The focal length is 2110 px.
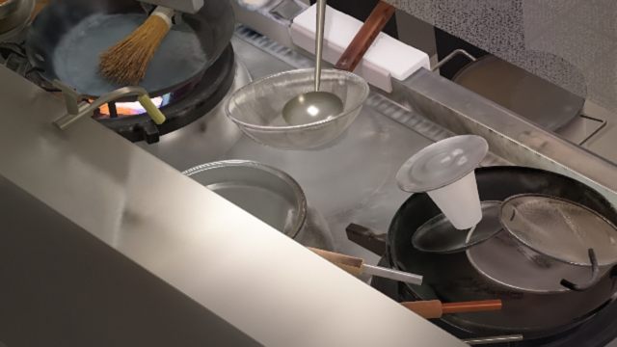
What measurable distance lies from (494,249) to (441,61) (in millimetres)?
895

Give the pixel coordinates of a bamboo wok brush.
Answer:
(142,50)

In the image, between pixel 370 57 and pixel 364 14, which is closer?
pixel 370 57

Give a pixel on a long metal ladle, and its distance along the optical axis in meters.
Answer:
(302, 107), 4.364 meters

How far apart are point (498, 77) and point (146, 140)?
818mm

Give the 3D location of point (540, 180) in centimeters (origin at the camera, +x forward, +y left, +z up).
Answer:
(390.9, -42.9, -1.3)

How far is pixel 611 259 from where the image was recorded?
3695 mm

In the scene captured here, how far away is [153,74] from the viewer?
4381 mm

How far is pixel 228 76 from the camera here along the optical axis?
170.96 inches

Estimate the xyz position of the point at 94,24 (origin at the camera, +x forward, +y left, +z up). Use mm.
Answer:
(4530, 458, 319)

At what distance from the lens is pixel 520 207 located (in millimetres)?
3787

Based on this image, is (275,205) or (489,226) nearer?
(489,226)

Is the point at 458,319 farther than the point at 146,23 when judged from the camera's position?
No

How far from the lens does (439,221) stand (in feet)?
12.664

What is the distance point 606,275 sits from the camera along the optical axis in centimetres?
377.7

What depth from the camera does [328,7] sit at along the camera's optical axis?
455.1cm

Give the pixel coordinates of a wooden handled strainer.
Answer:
(278, 89)

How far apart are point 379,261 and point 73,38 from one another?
100.7 centimetres

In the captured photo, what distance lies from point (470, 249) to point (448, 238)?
0.059 meters

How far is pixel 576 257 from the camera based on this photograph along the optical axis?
3.681 meters
